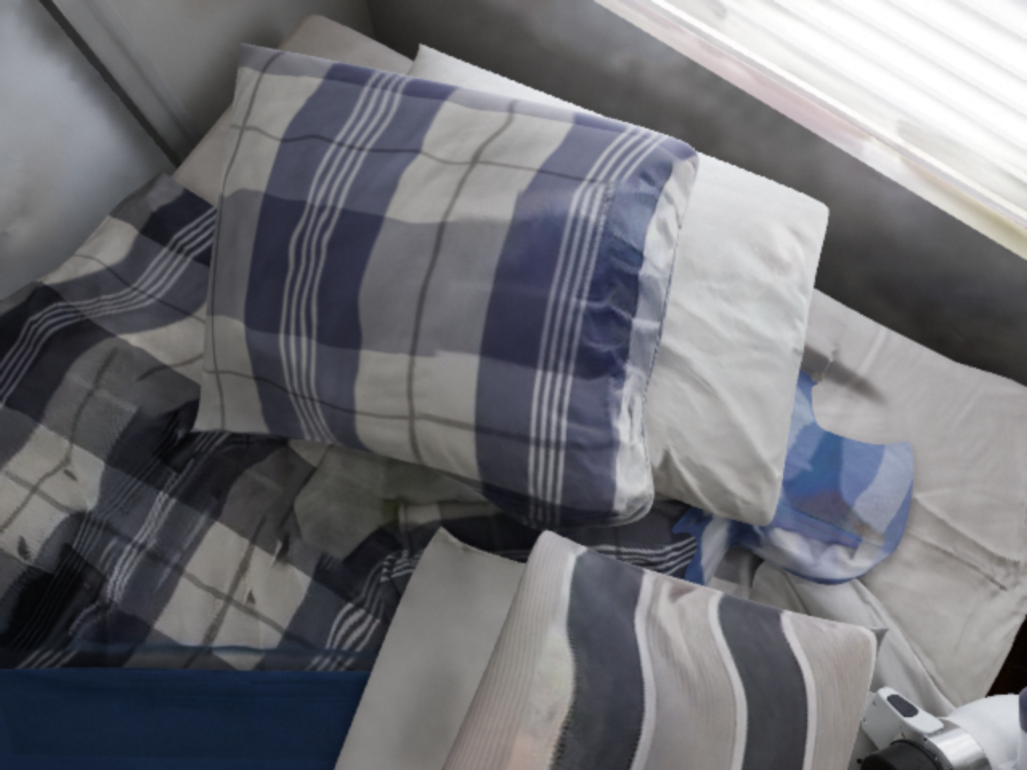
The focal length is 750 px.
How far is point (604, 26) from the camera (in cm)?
122.4
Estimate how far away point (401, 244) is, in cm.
80.1
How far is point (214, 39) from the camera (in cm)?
130.7
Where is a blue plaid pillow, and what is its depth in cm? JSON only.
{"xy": [350, 249], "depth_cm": 81.9}
